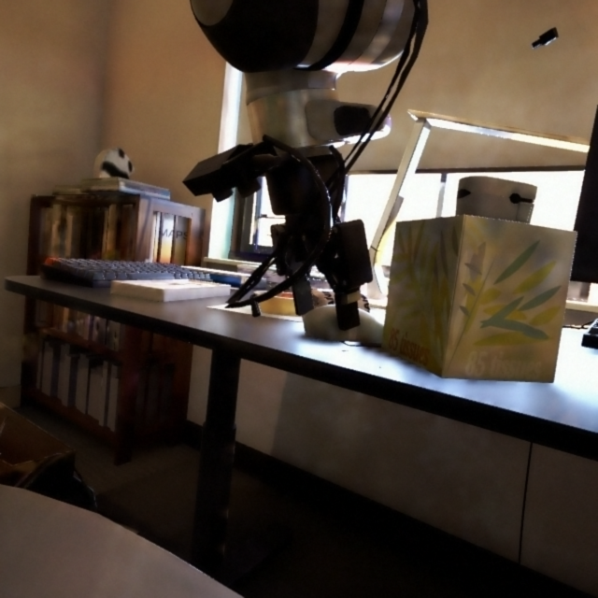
### What's the depth of the white flat box at pixel <183, 292> in this frame?
a: 1.381 m
b: 0.469 m
c: 0.672 m
d: 0.964 m
c

### Looking at this photo, what's the depth of the spot at pixel <334, 520>?
a: 1.418 m
b: 2.883 m
c: 0.698 m
a

### How far does the white flat box at pixel <183, 292> sit from the white desk lamp at pixel <377, 291>?
a: 0.442 m
b: 1.865 m
c: 0.908 m
a

### Looking at this photo, would you say the white desk lamp at pixel <377, 291> is nearer to the camera than the spot at pixel <347, 55>?
a: Yes
b: No
b

